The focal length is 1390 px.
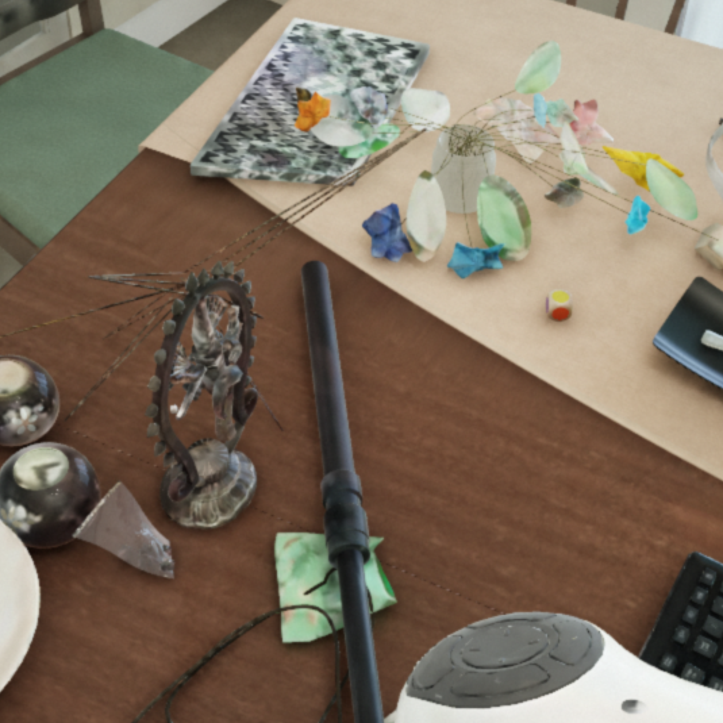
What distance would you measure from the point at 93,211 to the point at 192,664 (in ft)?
1.686

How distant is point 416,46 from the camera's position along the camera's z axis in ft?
4.946

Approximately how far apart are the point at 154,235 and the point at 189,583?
0.399m

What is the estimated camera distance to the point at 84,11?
7.011ft

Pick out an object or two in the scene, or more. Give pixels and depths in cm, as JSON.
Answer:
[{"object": "dark spiked sculpture", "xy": [211, 483], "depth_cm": 106.3}, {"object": "long black pole", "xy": [349, 552], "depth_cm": 99.8}, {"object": "artificial flowers", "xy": [465, 164], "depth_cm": 129.1}]

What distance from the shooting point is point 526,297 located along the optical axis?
4.111ft

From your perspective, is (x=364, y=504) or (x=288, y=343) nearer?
(x=364, y=504)

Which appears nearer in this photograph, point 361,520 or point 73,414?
point 361,520

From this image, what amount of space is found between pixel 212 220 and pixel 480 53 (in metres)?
0.394

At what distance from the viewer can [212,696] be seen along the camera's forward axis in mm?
966

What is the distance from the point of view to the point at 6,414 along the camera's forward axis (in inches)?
42.43

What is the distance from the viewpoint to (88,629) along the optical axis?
1.001m

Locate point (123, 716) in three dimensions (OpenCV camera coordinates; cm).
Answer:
(-16.3, 24.4, 95.3)

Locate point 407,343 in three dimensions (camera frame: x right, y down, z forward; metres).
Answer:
(0.040, -0.015, 1.217)

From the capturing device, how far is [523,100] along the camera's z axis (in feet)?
4.811

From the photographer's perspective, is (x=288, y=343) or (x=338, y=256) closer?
(x=288, y=343)

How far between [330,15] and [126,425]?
63.5 cm

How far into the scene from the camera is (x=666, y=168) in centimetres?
124.2
